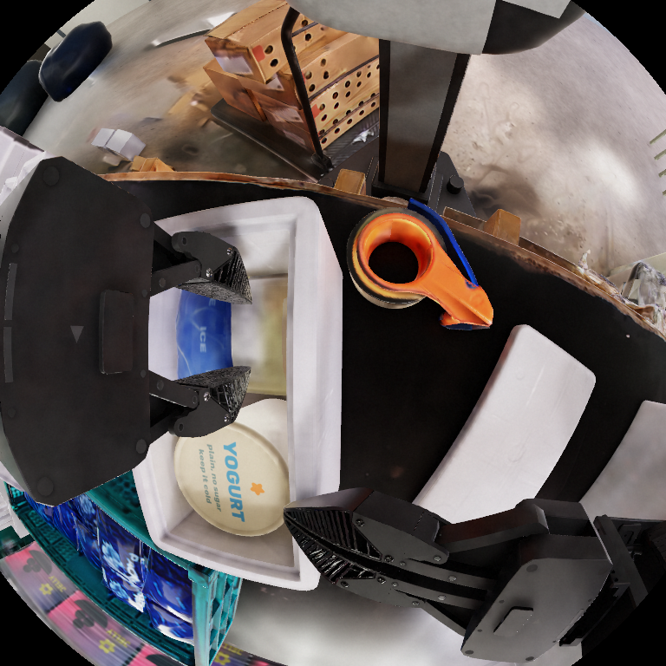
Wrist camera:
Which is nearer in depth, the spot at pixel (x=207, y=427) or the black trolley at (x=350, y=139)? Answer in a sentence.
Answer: Between the spot at pixel (x=207, y=427) and the black trolley at (x=350, y=139), the one closer to the camera is the spot at pixel (x=207, y=427).
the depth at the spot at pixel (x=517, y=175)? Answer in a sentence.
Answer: The photo places the spot at pixel (x=517, y=175) at a depth of 41.4 inches.
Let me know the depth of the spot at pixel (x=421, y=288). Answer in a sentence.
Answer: The spot at pixel (x=421, y=288) has a depth from the camera of 10.3 inches.
